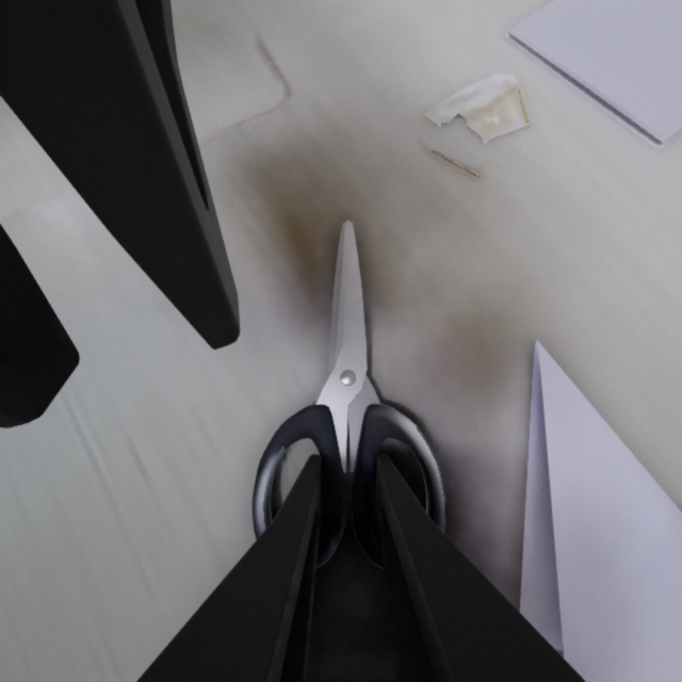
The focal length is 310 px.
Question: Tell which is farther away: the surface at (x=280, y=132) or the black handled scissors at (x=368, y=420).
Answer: the surface at (x=280, y=132)

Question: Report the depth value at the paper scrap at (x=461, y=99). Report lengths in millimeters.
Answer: 154 millimeters

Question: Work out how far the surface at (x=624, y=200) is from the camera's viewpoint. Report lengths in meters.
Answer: 0.14 meters

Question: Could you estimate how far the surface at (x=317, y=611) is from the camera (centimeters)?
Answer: 10 centimeters

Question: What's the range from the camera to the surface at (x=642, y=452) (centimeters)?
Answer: 11 centimeters

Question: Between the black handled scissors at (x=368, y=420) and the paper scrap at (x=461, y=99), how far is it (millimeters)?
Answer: 162 millimeters

